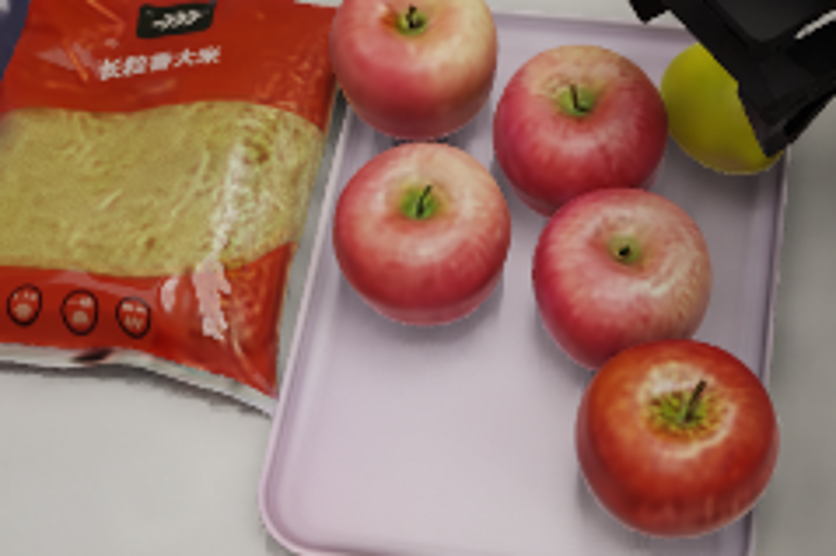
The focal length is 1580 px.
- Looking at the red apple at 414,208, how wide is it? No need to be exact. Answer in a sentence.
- The width of the red apple at 414,208 is 8 centimeters.
